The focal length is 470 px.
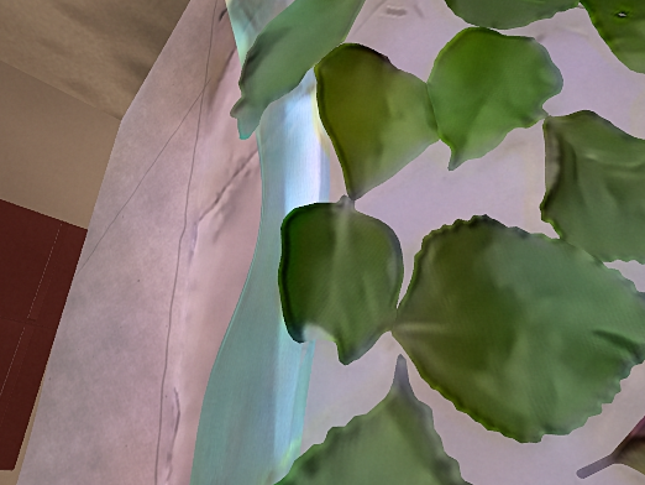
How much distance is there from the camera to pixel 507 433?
126mm

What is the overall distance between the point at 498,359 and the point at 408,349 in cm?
2.8

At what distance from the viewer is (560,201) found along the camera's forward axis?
16.2 centimetres

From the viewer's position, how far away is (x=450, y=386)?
0.134 meters

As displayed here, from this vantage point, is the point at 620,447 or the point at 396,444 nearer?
the point at 396,444

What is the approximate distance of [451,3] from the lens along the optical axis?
23.3 cm

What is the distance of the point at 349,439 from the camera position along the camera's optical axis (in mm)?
92

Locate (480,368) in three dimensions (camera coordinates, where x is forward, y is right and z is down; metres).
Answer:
(0.138, 0.049, 0.039)

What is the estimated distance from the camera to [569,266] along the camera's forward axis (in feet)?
0.493

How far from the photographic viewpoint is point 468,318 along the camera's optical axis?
0.493ft

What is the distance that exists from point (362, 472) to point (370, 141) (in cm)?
12.9

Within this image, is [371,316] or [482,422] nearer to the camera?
[482,422]

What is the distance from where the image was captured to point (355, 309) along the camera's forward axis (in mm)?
155

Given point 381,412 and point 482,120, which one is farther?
point 482,120

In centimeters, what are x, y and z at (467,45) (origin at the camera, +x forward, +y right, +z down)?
(21.3, 6.7, -8.9)

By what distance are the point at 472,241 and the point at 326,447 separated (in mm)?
91

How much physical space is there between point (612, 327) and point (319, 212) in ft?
0.338
